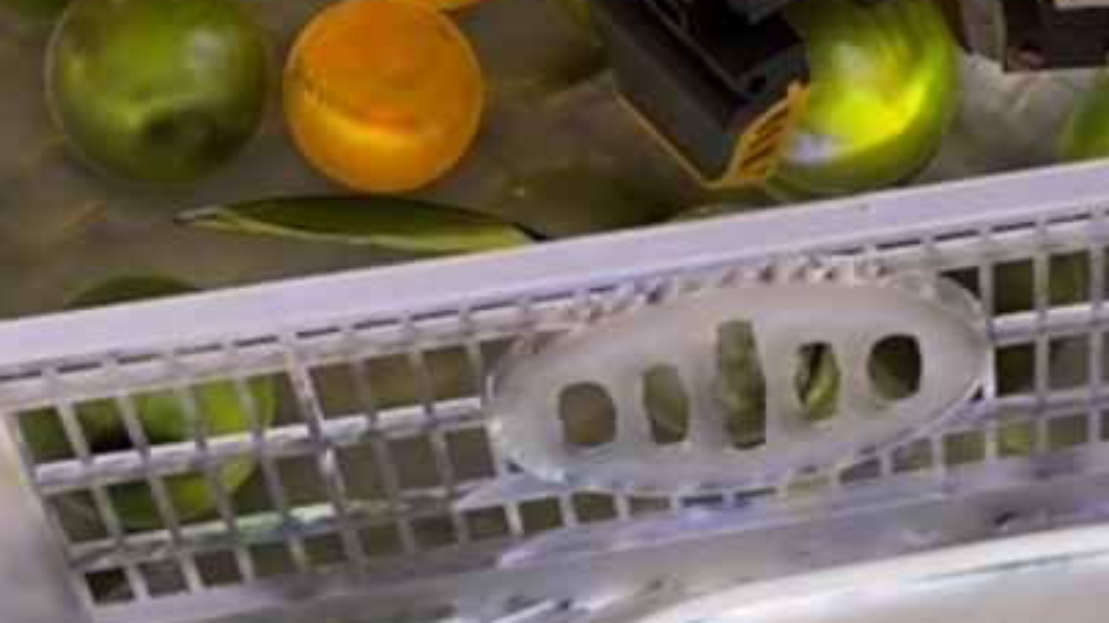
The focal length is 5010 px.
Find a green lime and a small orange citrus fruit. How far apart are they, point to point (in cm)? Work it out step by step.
Green lime: at (138, 69), depth ~ 128.7 cm
Small orange citrus fruit: at (358, 108), depth ~ 129.4 cm
Difference in the image plane ~ 5.6 cm
Depth difference = 129.4 - 128.7 = 0.7 cm
Straight-line distance = sqrt(difference in the image plane**2 + depth difference**2) = sqrt(5.6**2 + 0.7**2) = 5.6 cm
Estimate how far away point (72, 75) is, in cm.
129.3
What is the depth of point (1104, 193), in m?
1.180
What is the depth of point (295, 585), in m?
1.262
